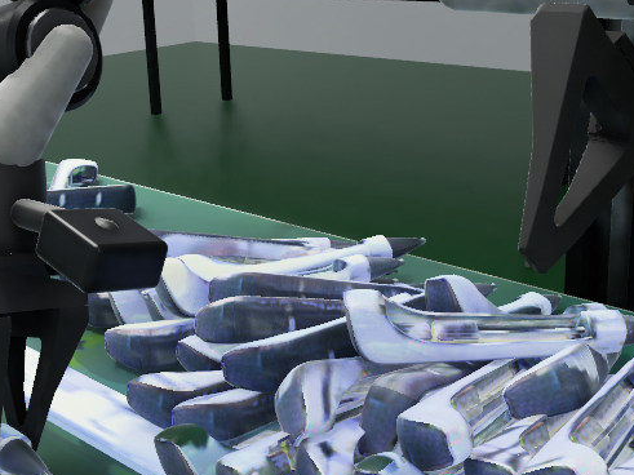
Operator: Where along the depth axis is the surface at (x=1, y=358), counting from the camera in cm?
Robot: 52.2 cm
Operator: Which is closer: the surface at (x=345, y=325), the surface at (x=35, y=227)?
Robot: the surface at (x=35, y=227)
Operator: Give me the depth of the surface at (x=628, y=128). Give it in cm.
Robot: 38.5 cm
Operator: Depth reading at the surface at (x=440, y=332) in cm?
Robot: 59.5 cm
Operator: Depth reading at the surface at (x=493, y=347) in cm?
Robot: 59.2 cm
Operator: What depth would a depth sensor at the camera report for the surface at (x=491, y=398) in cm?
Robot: 57.5 cm
